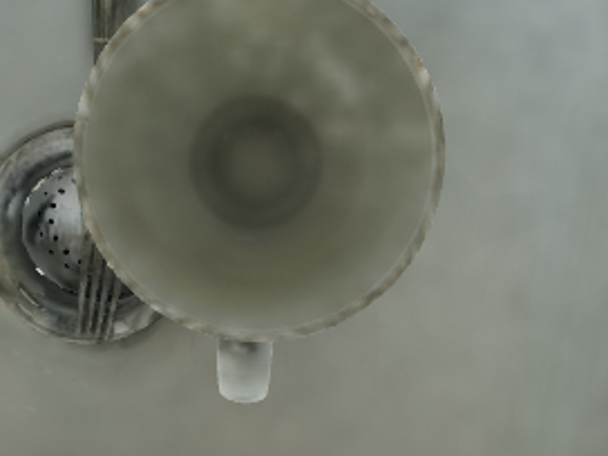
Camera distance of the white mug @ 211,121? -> ~273 mm
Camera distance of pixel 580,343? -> ~290 mm
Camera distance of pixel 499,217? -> ~306 mm
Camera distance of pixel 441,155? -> ~147 mm
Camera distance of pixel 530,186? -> ~304 mm
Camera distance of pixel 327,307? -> ~160 mm
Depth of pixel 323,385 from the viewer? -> ~300 mm
